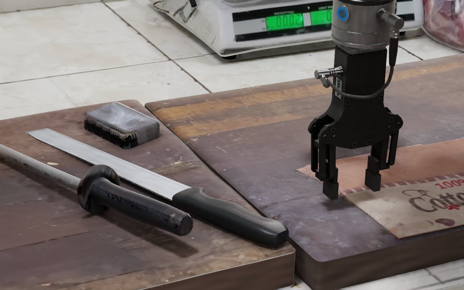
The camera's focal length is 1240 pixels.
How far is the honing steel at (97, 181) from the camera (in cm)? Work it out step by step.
Actual size ~ 4.7 cm
Opposite edges: (89, 212), (102, 164)
Size in pixels = sqrt((102 - 89)**2 + (212 - 164)**2) = 50 px
Distance from the camera = focal length * actual size / size in pixels = 1240 * 4.7 / 50 = 116.6 cm
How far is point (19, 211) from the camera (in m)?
1.174
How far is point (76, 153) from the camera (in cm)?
128.4
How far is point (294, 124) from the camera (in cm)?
137.3
